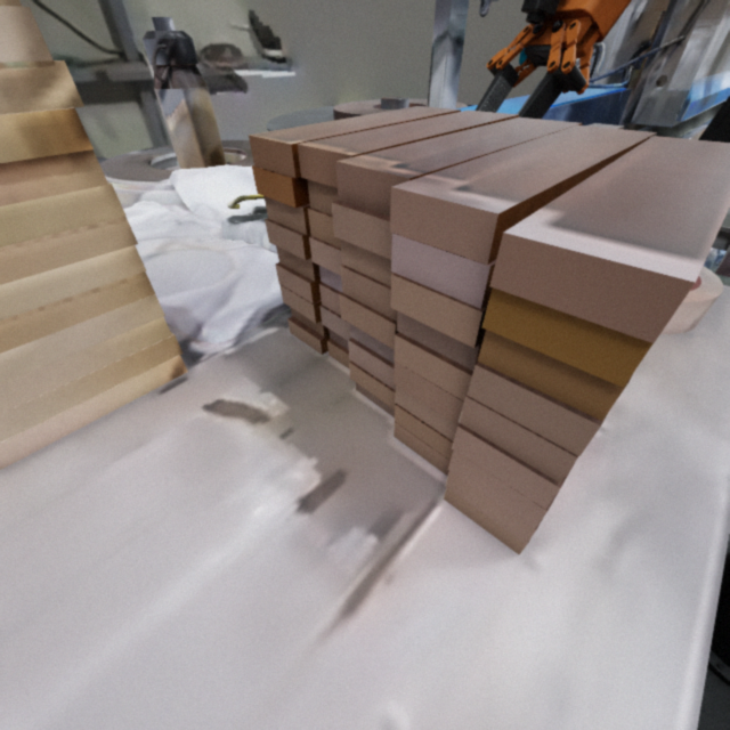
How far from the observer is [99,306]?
0.727 feet

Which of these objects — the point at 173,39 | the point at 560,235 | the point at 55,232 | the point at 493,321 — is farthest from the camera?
the point at 173,39

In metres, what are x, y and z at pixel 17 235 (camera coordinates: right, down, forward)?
(-0.175, -0.065, 0.180)

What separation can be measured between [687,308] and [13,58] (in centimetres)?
44.9

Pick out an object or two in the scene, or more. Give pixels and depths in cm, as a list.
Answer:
- tan board (92, 242): 20.4 cm
- brown board (655, 230): 10.0 cm

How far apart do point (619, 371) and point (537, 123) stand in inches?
8.51

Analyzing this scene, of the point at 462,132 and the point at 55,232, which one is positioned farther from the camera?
the point at 462,132

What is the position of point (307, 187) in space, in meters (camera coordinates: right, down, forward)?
(-0.036, -0.111, 0.223)

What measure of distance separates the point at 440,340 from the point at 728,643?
69.0 centimetres

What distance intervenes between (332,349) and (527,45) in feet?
1.240

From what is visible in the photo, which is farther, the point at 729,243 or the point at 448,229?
the point at 729,243

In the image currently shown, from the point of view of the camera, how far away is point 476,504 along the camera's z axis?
18.0 cm

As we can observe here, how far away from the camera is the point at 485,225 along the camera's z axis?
0.117 metres

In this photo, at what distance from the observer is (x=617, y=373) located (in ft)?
0.334

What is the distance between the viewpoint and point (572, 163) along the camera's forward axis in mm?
158

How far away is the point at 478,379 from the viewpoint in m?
0.140

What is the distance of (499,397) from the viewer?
13.8cm

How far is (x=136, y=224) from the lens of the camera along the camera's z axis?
526 mm
